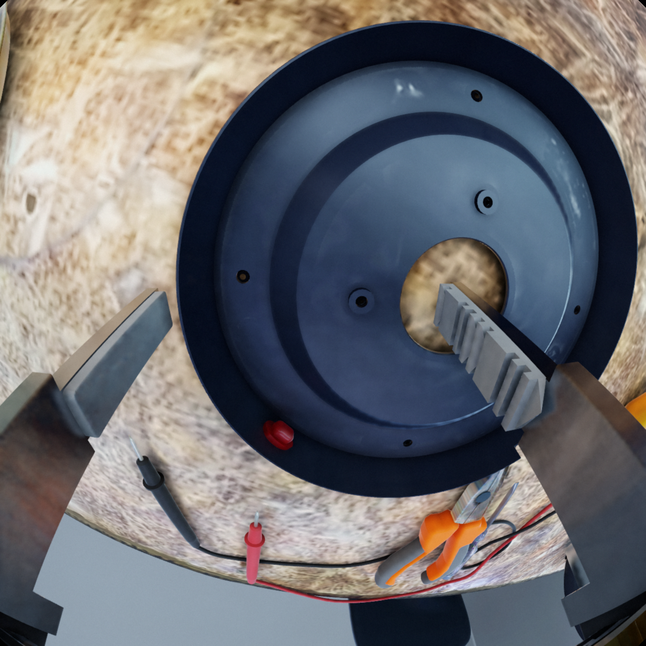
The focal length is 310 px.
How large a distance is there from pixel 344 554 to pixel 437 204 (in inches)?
8.01

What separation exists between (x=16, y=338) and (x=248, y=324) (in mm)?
118

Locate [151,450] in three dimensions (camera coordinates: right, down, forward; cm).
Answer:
(-7.8, 5.8, 11.9)

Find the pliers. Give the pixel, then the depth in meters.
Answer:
(448, 523), 0.137 meters

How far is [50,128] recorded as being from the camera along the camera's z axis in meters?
0.063

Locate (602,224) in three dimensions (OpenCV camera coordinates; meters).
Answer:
(0.107, -0.038, 0.081)

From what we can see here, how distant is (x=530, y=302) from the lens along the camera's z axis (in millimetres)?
89

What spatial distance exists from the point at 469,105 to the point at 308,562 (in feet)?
0.829

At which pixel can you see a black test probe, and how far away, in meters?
(152, 479), 0.115 meters

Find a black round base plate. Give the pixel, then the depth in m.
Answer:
[361,154], 0.072 m

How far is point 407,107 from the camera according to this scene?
70 mm

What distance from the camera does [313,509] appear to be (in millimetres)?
139

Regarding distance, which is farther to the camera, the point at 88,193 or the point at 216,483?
the point at 216,483

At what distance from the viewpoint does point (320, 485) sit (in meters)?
0.100

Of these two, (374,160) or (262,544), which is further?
(262,544)

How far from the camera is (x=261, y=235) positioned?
0.084 m

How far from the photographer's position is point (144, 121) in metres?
0.069

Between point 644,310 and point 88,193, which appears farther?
point 644,310

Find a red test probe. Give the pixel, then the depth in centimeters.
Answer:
(254, 537), 13.5 centimeters

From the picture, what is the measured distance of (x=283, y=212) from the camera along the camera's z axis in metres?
0.081

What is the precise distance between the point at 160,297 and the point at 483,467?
13.4cm
